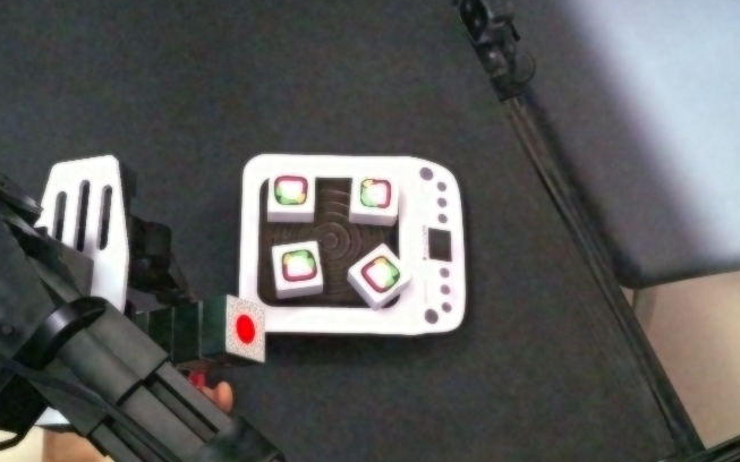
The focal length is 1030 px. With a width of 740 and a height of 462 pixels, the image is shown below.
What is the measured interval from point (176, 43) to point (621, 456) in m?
0.522

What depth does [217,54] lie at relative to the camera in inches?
36.54

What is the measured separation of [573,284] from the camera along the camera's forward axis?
2.857 ft

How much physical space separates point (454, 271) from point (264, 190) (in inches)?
6.63

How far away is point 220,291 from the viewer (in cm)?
84.3

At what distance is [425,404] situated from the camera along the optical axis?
821mm

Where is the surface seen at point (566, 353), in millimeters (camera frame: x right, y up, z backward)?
(160, -101, -847)

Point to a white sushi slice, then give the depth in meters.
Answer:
(375, 270), 0.802 meters

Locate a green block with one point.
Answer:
[232,327]

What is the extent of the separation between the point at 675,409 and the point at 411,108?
0.340 m

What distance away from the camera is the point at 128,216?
0.578 m

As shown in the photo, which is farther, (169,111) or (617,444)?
(169,111)

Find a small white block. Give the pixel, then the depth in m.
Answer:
(381, 210), 0.822 m

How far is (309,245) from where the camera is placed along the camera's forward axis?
806mm

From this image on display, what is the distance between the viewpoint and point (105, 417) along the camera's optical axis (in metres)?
0.375

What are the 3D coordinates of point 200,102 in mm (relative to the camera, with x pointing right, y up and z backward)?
(-150, 113, -908)

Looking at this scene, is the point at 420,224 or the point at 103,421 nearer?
the point at 103,421

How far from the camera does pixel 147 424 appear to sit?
37.4 cm

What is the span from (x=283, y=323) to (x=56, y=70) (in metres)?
0.318
